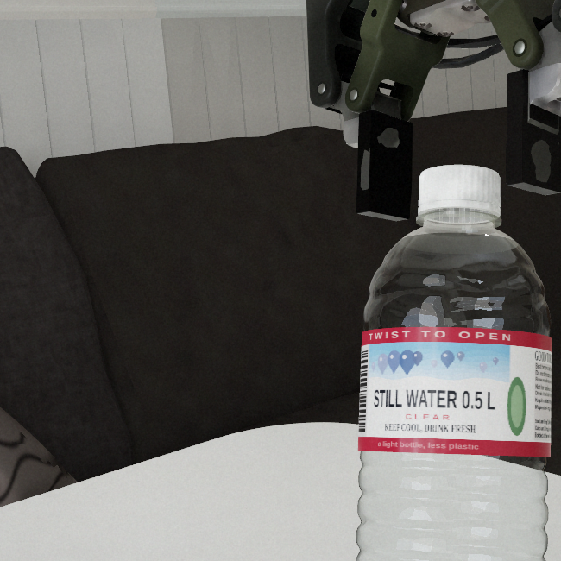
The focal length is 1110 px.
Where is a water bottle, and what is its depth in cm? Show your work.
Location: (470, 438)
Endpoints: (359, 406), (550, 410)
Apparent span = √((550 - 359)² + (410 - 406)²) = 191 px
Physical span ≈ 6.2 cm
Distance from the camera = focal length × physical span / apparent span = 1110 × 6.2 / 191 = 36.0 cm
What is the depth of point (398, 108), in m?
0.420
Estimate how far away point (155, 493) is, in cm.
65.6
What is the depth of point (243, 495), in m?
0.641
